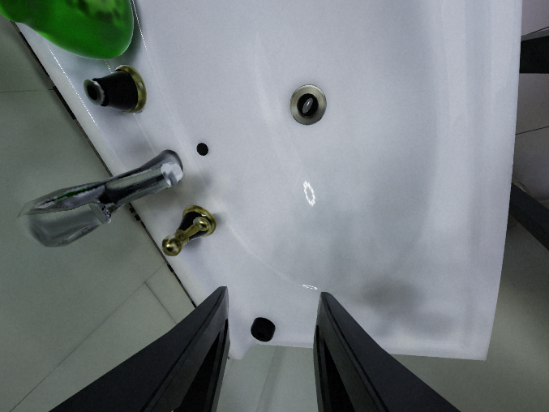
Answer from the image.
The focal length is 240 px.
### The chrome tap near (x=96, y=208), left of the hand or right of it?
For the chrome tap near (x=96, y=208), it's left.

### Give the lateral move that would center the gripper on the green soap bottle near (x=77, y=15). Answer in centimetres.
Close to 20.5 centimetres left.

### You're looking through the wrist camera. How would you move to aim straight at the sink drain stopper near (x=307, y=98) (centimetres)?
It needs 4.9 centimetres right and 7.2 centimetres up.

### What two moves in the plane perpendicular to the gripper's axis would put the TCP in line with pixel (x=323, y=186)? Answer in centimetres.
It's 8.7 centimetres right and 7.8 centimetres down in the gripper's frame.

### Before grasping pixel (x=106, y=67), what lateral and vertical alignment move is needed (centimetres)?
Jog 24.5 centimetres left and 11.2 centimetres up.

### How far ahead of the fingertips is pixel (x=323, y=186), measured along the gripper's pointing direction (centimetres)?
About 38.0 centimetres along the axis.

